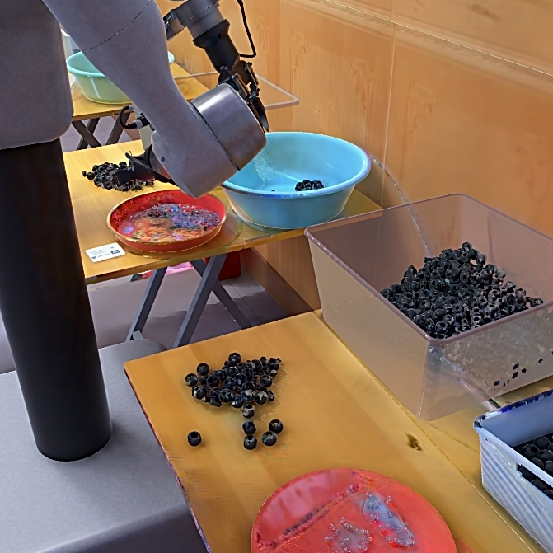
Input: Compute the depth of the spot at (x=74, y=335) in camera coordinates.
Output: Maybe 103.0 cm.
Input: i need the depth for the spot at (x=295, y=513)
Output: Approximately 73.2 cm.
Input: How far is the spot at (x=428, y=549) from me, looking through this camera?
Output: About 69.7 cm.
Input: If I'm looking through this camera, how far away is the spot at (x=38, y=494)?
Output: About 107.1 cm.
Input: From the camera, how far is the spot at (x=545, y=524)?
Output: The camera is 69.0 cm from the spot at (x=545, y=524).
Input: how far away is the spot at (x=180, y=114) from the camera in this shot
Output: 72.9 cm, roughly.
